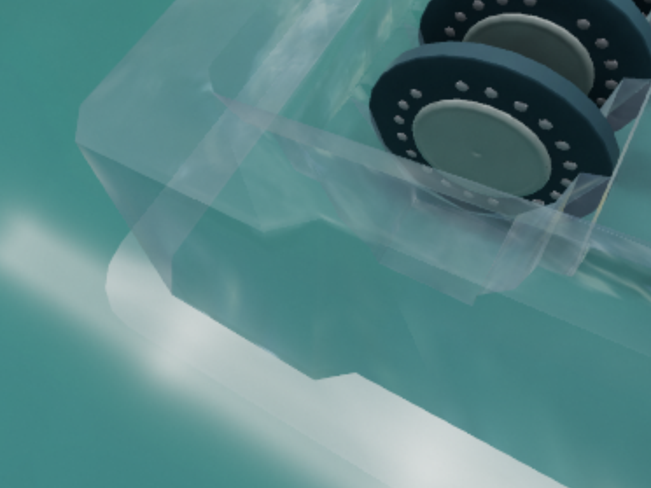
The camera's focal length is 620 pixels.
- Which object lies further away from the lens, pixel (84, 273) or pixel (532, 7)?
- Pixel (84, 273)
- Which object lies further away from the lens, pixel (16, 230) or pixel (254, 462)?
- Pixel (16, 230)
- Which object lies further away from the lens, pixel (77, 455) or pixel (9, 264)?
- Pixel (9, 264)
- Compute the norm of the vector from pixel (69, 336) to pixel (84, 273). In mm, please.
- ~14 millimeters
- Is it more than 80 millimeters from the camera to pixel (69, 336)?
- Yep
